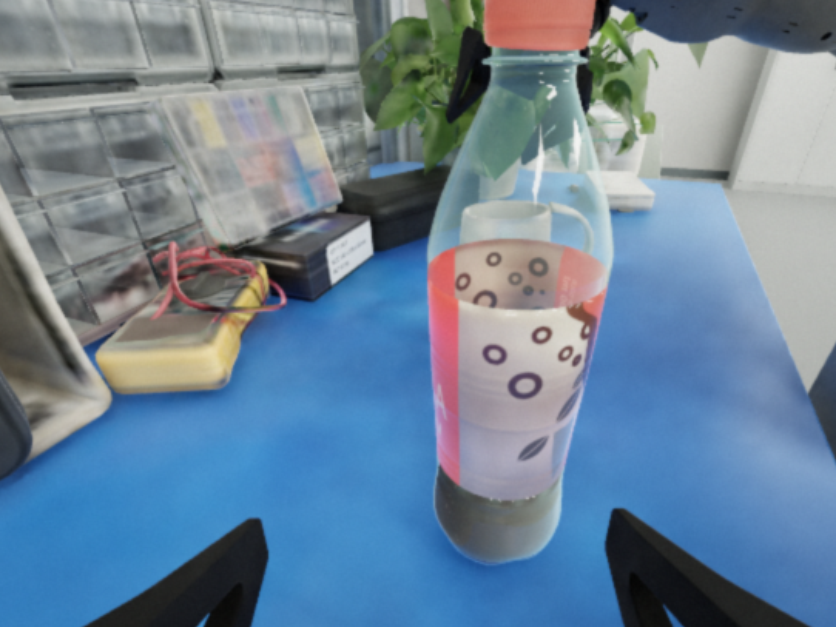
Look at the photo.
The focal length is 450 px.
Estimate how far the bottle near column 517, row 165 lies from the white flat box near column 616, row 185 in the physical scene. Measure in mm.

approximately 745 mm

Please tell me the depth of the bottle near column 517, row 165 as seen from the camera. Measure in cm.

approximately 12.4 cm

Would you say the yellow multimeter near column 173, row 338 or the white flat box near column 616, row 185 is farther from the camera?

the white flat box

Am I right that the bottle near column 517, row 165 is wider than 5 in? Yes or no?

no

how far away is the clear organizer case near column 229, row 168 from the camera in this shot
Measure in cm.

approximately 43.0 cm

